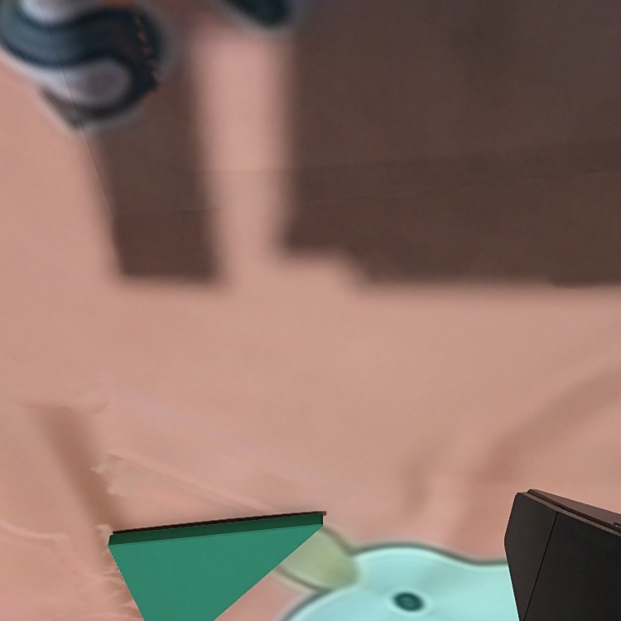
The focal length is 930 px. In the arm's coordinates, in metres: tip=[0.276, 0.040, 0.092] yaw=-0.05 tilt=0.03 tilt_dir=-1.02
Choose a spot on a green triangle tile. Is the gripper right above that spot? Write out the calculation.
Green triangle tile: at (233, 555)
Spot straight below the gripper: (232, 224)
Error right in the image ≈ -0.004 m
Error up in the image ≈ -0.106 m
Image right, in the arm's axes = (cos(yaw), sin(yaw)) = (cos(-0.05), sin(-0.05)) = (0.999, -0.050)
Image up, in the arm's axes = (-sin(yaw), cos(yaw)) = (0.050, 0.999)
Move = error right × image right + error up × image up = -0.004 × (0.999, -0.050) + (-0.106) × (0.050, 0.999) = (-0.009, -0.106) m
New position = tip + move = (0.276, 0.040) + (-0.009, -0.106) = (0.267, -0.066) m
Length of the move = √((-0.009)² + (-0.106)²) = 0.106 m
Lined up (within 0.02 m)? 0.106 ≥ 0.02, so no
